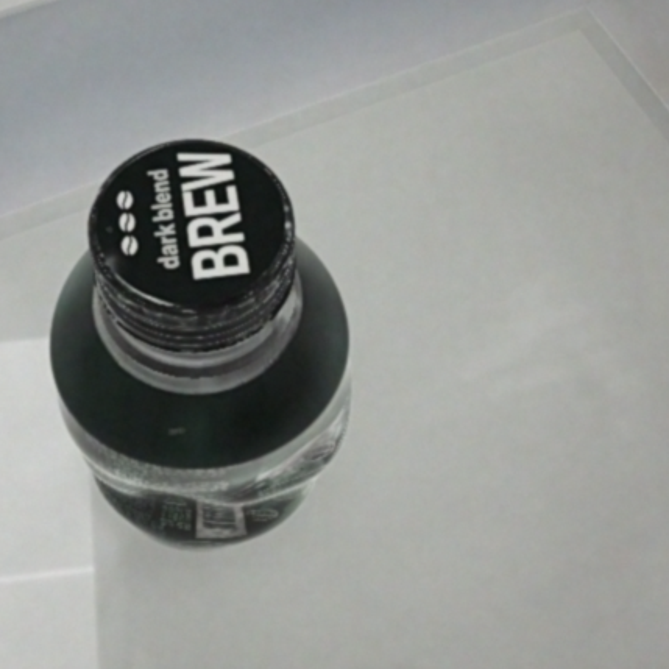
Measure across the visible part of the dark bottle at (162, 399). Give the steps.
True size ≈ 6.4 cm
Opposite edges: (59, 406), (352, 387)
Apparent size = √((352 − 59)² + (406 − 387)²) = 294 px
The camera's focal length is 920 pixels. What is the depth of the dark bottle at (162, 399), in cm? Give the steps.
Depth = focal length × true size / apparent size = 920 × 6.4 / 294 = 20.0 cm
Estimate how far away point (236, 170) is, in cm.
16.7
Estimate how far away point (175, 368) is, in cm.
17.7
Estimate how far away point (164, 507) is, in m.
0.242
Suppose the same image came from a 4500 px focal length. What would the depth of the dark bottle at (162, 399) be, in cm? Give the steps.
Depth = focal length × true size / apparent size = 4500 × 6.4 / 294 = 98.0 cm
